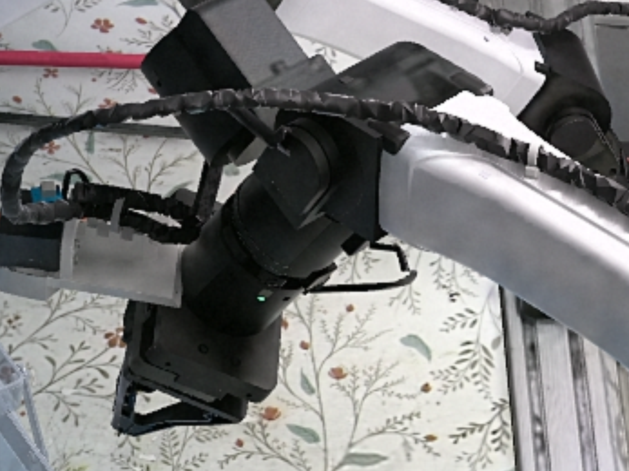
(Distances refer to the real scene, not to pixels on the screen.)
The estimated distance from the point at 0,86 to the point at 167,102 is 0.8 meters.
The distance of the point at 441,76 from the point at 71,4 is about 0.8 meters.
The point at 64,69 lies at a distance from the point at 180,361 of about 0.7 meters.
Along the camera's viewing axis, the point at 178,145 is 1.7 meters out.
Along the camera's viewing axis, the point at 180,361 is 1.2 meters out.
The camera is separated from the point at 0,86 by 1.8 meters.
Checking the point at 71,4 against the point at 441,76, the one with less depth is the point at 441,76.
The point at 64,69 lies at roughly 1.8 meters from the camera.
